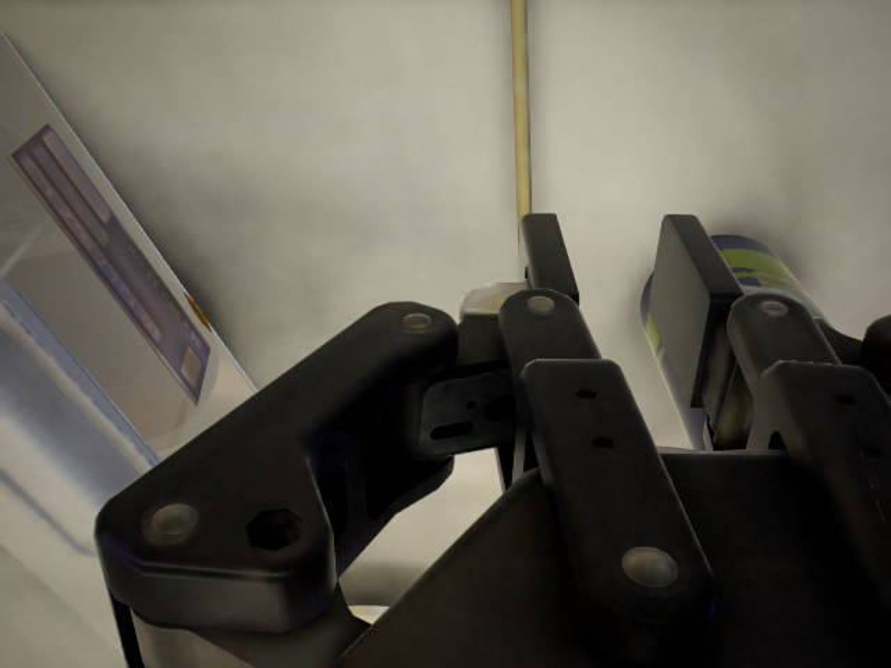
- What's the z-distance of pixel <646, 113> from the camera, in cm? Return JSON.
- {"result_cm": 26.3}
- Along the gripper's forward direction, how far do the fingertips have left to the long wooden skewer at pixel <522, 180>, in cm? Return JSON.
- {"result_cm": 10.1}
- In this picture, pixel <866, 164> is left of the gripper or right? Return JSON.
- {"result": "right"}
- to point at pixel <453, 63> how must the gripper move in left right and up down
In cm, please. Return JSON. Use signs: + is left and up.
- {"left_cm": 3.0, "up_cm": 1.3}
